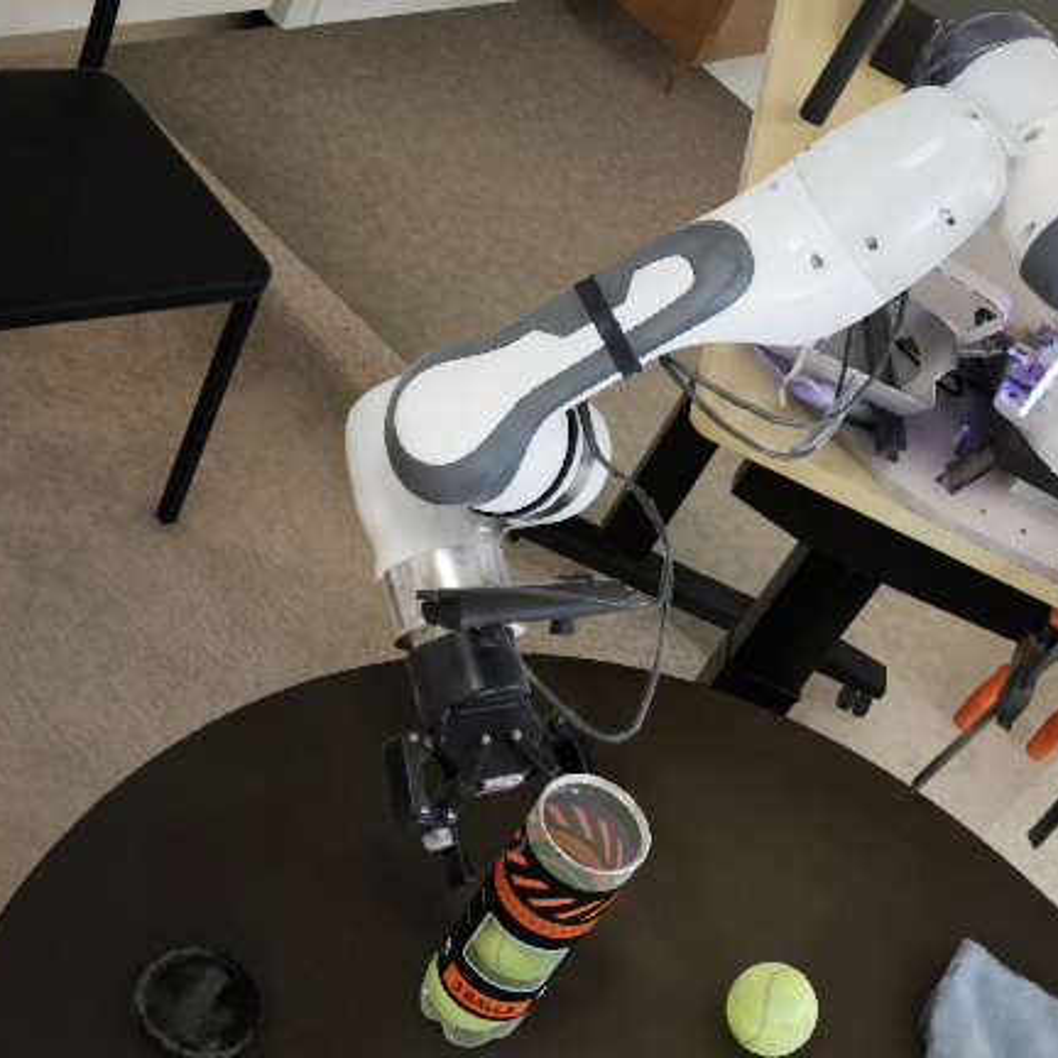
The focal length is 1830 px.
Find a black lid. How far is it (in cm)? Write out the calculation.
Pixel: (182, 1000)
Edge pixels: (132, 1002), (262, 1002)
Size in the image = 262 − 132 = 130 px
Physical size ≈ 8.1 cm
Depth = focal length × physical size ÷ size in the image = 1830 × 8.1 ÷ 130 = 114.0 cm
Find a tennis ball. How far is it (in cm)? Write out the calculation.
Pixel: (767, 995)
Edge pixels: (727, 1009), (817, 1009)
Size in the image = 817 − 727 = 90 px
Physical size ≈ 6.5 cm
Depth = focal length × physical size ÷ size in the image = 1830 × 6.5 ÷ 90 = 132.2 cm
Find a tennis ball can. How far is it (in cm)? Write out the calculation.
Pixel: (574, 848)
Edge pixels: (485, 876), (577, 947)
Size in the image = √((577 − 485)² + (947 − 876)²) = 116 px
Physical size ≈ 7.4 cm
Depth = focal length × physical size ÷ size in the image = 1830 × 7.4 ÷ 116 = 116.7 cm
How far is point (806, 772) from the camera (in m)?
1.595
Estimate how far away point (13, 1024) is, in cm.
109.1
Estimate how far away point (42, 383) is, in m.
2.565
